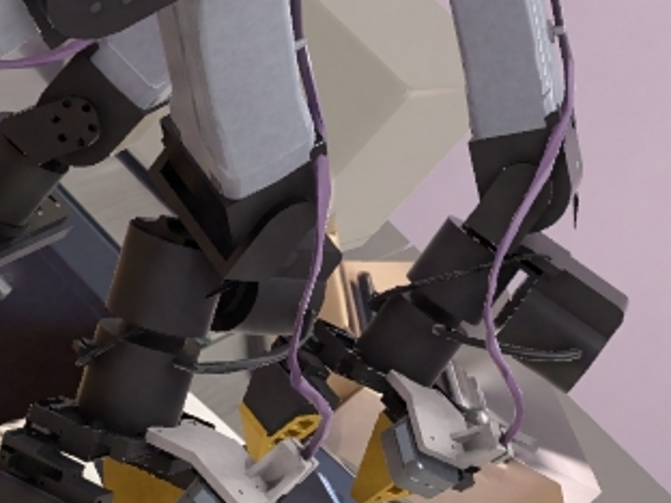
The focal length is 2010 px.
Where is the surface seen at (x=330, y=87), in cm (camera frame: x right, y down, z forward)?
(-0.4, -12.9, 159.1)

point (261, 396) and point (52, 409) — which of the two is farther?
point (261, 396)

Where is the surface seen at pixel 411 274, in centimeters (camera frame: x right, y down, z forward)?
(4.9, 1.5, 131.2)

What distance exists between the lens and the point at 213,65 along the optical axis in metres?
0.906

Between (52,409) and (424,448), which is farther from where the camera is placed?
(424,448)

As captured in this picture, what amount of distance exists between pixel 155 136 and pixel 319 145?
26.58 inches

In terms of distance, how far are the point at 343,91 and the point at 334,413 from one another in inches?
10.47

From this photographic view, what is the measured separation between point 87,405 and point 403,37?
706 millimetres

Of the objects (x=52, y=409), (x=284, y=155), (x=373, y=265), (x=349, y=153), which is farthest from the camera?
(x=373, y=265)

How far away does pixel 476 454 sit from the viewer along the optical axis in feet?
4.163

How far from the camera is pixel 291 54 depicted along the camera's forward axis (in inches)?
36.84

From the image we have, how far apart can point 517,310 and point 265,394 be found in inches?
6.58

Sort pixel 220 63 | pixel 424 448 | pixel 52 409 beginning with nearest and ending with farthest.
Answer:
pixel 220 63 → pixel 52 409 → pixel 424 448

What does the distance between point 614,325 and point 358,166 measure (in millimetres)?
400

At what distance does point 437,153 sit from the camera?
1.845m

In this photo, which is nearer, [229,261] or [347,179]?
[229,261]

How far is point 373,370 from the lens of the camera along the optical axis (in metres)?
1.288

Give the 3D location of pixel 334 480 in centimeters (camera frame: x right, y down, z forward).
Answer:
(-0.1, 16.4, 144.7)

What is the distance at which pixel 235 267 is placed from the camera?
3.330ft

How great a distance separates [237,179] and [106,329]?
0.133 metres

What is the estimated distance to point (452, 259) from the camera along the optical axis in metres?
1.294

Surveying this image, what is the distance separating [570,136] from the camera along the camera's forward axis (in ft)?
4.235

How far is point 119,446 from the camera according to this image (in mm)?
1026
